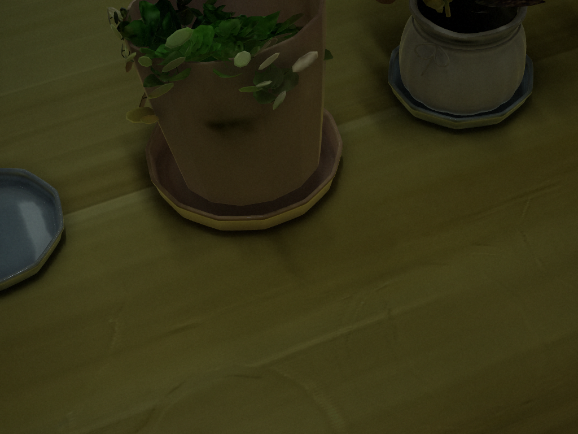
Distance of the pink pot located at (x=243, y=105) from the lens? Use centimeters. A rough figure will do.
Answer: The camera is 66cm from the pink pot located at (x=243, y=105).
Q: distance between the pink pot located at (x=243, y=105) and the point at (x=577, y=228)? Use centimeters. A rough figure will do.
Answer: I'd say 24cm.
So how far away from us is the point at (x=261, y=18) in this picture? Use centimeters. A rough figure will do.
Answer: The camera is 67cm from the point at (x=261, y=18).
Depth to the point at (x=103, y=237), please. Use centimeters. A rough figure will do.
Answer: It's 74cm away.
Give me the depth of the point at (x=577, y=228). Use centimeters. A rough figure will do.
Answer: Maybe 73cm.
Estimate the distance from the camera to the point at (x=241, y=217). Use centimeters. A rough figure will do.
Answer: Close to 72cm.
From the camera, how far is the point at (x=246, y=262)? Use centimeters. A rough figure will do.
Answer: Roughly 72cm from the viewpoint.
